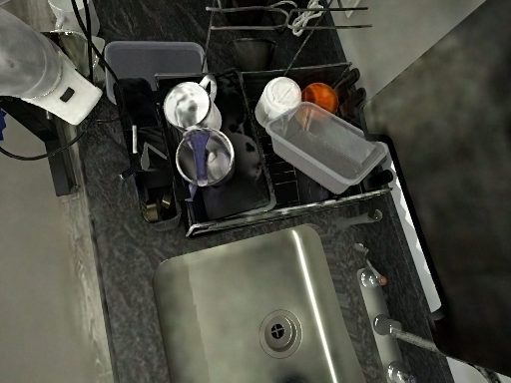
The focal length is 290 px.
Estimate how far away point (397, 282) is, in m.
0.643
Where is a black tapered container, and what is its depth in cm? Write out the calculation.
Location: (252, 54)
Opposite edges: (232, 54), (274, 54)
Span in pixels = 274 - 232 = 42 px
Actual span: about 9.7 cm
Depth = focal length * actual span / span in pixels = 290 * 9.7 / 42 = 67.0 cm
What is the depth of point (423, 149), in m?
0.295
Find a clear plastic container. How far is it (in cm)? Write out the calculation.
Location: (351, 155)
Opposite edges: (280, 114), (367, 173)
Span in pixels = sqrt((367 - 280)^2 + (173 - 114)^2) = 105 px
Actual span: about 18.9 cm
Depth = focal length * actual span / span in pixels = 290 * 18.9 / 105 = 52.2 cm
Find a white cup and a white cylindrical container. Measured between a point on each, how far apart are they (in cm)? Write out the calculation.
White cup: at (188, 110), depth: about 54.7 cm
White cylindrical container: at (290, 97), depth: about 55.9 cm
Gap in the image plane: about 19.6 cm
Depth gap = 55.9 - 54.7 = 1.2 cm
Distance = sqrt(gap in the image plane^2 + depth gap^2) = sqrt(19.6^2 + 1.2^2) = 19.6 cm
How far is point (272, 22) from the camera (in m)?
0.778
